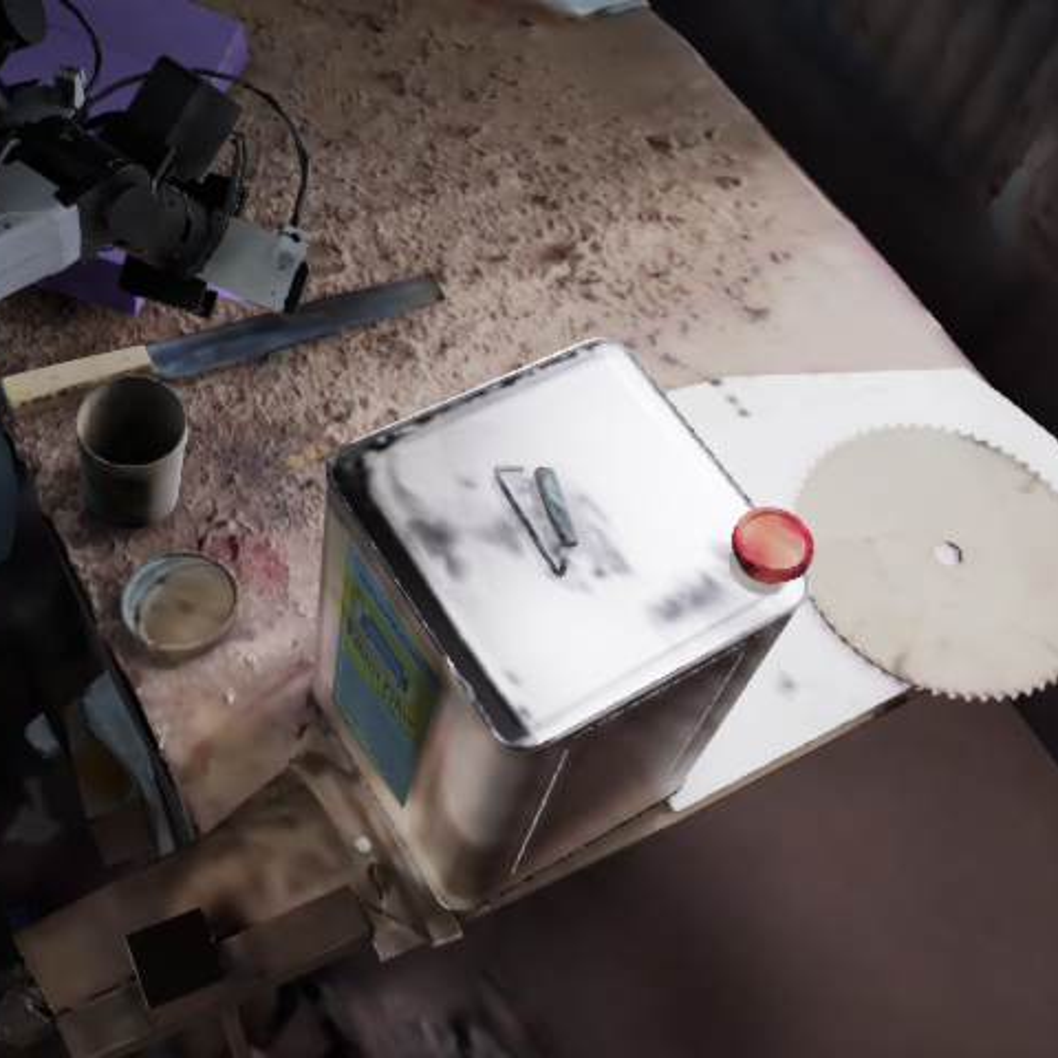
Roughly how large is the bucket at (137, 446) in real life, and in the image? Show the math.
Physical span: about 13.4 cm
Endpoints: (131, 374), (131, 528)
Apparent span = 528 - 374 = 154 px
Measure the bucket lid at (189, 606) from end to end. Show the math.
Physical span: about 9.8 cm
Endpoints: (121, 606), (239, 606)
Apparent span = 239 - 121 = 118 px
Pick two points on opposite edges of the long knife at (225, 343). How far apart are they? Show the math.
Physical span: about 43.3 cm
Endpoints: (4, 399), (440, 290)
Apparent span = sqrt((440 - 4)^2 + (399 - 290)^2) = 449 px
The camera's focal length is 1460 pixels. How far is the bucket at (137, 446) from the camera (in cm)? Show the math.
Depth = focal length * physical span / apparent span = 1460 * 13.4 / 154 = 127.0 cm
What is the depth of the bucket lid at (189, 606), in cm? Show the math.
Depth = focal length * physical span / apparent span = 1460 * 9.8 / 118 = 121.3 cm
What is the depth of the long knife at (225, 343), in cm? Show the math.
Depth = focal length * physical span / apparent span = 1460 * 43.3 / 449 = 140.8 cm
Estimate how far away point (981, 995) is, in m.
2.11
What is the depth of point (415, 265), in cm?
148.7
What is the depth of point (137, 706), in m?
1.34
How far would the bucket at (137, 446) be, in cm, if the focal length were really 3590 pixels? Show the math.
Depth = focal length * physical span / apparent span = 3590 * 13.4 / 154 = 312.4 cm
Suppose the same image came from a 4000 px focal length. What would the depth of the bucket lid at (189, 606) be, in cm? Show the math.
Depth = focal length * physical span / apparent span = 4000 * 9.8 / 118 = 332.2 cm
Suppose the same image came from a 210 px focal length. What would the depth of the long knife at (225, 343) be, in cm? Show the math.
Depth = focal length * physical span / apparent span = 210 * 43.3 / 449 = 20.3 cm
